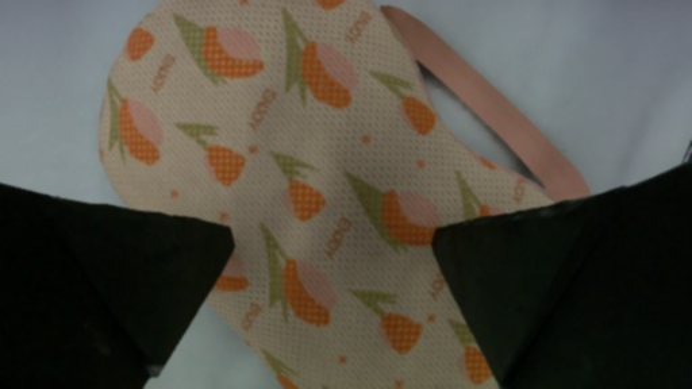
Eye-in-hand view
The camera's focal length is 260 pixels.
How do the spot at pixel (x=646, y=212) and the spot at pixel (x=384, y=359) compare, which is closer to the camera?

The spot at pixel (x=646, y=212).

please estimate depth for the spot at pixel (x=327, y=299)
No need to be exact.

13 cm.

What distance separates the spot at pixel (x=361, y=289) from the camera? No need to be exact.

12 cm.

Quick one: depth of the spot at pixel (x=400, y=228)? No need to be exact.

12 cm.

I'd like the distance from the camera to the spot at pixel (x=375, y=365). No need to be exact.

13 cm.

